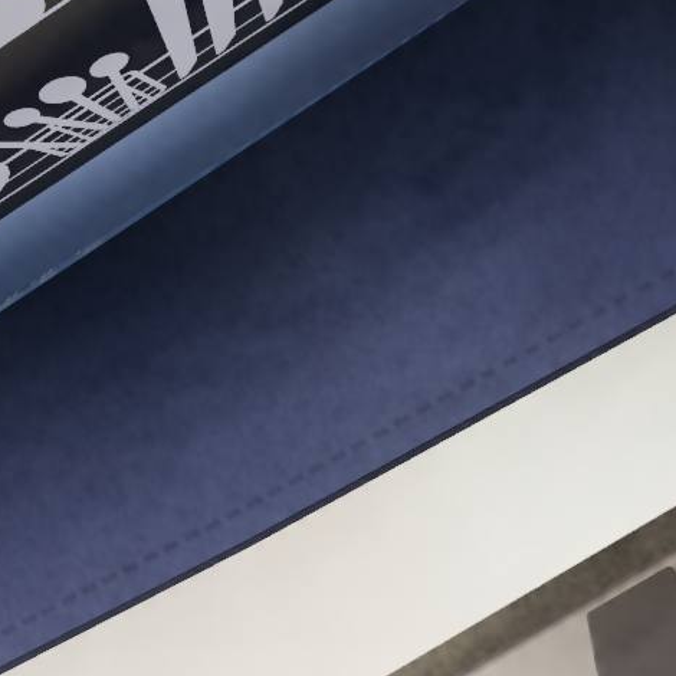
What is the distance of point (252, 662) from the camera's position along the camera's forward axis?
0.473m

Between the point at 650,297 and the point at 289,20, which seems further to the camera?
the point at 650,297

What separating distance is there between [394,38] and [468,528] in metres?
0.180

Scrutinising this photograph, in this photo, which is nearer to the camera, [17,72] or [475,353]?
[17,72]

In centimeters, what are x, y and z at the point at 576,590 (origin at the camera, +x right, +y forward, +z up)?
(22.0, 117.7, -23.3)

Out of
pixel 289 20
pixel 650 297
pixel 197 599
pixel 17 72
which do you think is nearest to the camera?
pixel 17 72

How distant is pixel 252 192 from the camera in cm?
46.3

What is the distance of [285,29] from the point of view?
0.306m

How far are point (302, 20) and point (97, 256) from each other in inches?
7.45

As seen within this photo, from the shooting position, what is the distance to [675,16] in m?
0.438

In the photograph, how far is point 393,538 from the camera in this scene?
463mm

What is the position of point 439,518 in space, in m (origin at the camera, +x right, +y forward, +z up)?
(0.037, 0.460, -0.065)

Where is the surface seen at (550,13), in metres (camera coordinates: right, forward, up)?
(0.075, 0.444, 0.115)

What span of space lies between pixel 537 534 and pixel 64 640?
182mm

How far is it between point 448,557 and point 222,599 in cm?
8.6

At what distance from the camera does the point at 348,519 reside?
465mm

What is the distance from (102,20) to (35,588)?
30.2 centimetres

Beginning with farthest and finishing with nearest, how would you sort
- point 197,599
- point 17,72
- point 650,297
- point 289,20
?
point 197,599 > point 650,297 > point 289,20 > point 17,72

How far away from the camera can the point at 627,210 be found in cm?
44.3

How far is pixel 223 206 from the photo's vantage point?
0.464m

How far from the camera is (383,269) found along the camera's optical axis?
0.457 metres

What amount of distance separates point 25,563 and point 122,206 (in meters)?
0.168
